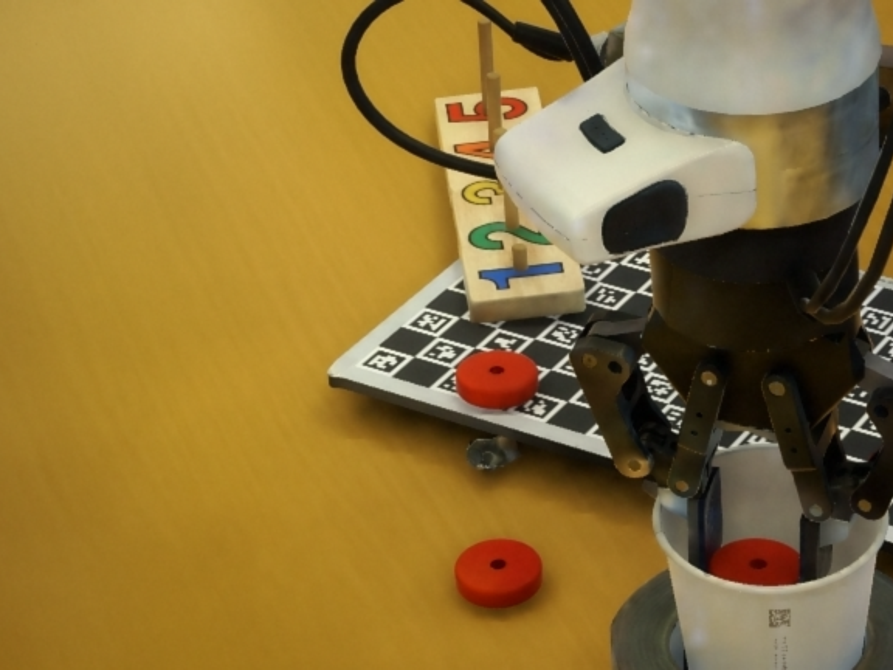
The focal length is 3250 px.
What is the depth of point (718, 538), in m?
1.247
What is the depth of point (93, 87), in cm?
173.0
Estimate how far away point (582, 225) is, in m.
1.077
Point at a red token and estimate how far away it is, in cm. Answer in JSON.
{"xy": [510, 574], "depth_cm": 136.0}
